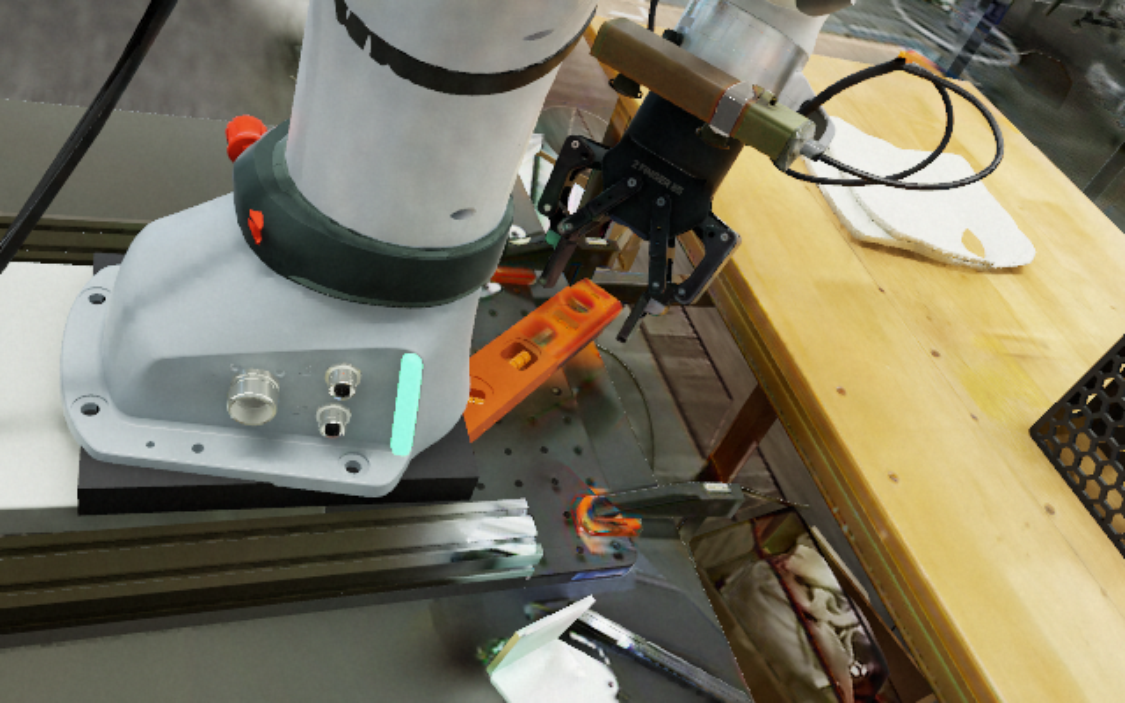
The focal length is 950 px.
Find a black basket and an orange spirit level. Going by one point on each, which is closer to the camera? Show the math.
Black basket: at (1053, 422), depth ≈ 73.8 cm
Orange spirit level: at (501, 389), depth ≈ 62.0 cm
Compare the depths: 62.0 < 73.8
Answer: orange spirit level
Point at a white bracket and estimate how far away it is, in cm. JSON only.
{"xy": [526, 677], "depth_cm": 51.1}
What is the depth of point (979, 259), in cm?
91.1
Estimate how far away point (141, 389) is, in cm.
46.2
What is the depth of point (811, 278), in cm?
81.8
